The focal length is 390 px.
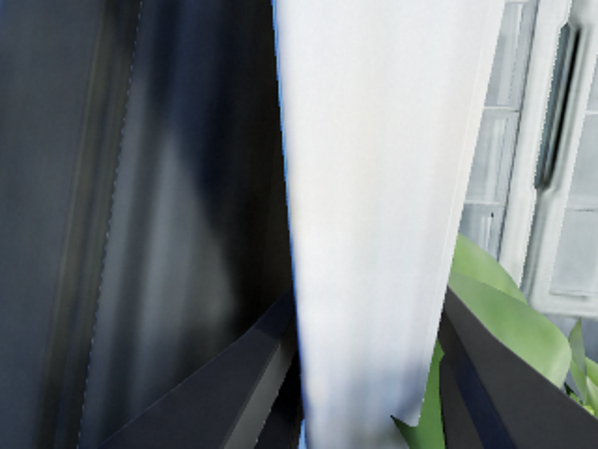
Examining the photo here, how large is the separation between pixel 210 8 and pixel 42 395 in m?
0.09

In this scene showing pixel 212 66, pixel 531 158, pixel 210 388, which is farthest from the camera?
pixel 531 158

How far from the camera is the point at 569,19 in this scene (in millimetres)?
176

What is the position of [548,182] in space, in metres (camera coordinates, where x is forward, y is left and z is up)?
(0.213, -0.157, 0.026)

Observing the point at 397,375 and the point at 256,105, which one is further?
the point at 256,105

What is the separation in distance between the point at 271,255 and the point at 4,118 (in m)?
0.07

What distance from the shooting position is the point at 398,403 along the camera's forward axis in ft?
0.25

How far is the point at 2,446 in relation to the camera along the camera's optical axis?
9.6 centimetres

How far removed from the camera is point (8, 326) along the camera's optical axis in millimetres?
96

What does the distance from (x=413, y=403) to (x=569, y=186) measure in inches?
8.12

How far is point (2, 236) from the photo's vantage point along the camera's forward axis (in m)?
0.10

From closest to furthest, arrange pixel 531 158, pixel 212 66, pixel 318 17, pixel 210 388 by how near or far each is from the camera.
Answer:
pixel 318 17, pixel 210 388, pixel 212 66, pixel 531 158

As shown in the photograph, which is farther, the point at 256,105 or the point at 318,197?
the point at 256,105

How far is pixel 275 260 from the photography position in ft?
0.36

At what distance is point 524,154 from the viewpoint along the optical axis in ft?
0.68

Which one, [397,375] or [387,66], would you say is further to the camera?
[397,375]

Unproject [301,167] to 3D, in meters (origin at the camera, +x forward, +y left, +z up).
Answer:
(0.047, -0.001, 0.007)

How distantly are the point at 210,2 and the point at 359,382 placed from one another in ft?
0.28

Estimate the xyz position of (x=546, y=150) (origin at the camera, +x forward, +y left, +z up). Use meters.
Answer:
(0.211, -0.156, 0.046)

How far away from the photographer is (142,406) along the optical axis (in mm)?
88

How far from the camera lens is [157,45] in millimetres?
88

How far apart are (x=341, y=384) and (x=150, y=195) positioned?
0.176 feet

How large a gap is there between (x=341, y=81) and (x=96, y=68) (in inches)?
2.87
